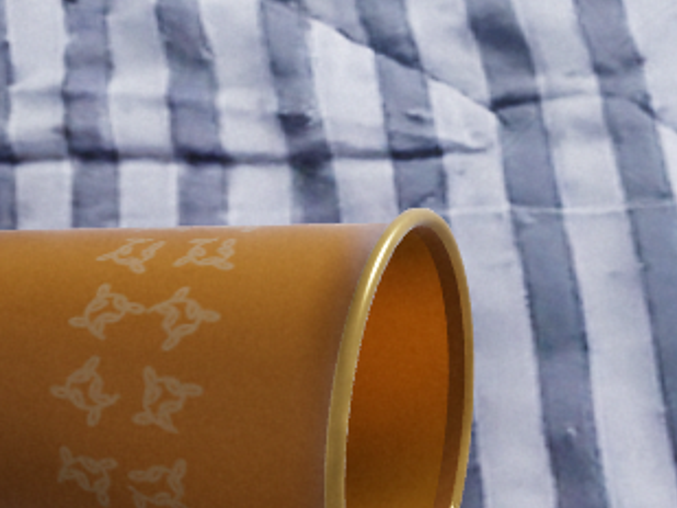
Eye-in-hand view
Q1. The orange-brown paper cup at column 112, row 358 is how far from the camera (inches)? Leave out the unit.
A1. 13.0

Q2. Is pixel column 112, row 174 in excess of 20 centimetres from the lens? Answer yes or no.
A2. yes

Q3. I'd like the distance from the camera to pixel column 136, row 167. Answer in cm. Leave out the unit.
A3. 42.2

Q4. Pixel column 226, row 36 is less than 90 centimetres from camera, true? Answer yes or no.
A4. yes

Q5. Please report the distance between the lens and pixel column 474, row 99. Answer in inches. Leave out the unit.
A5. 16.6

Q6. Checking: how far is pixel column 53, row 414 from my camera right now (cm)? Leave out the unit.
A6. 33.4

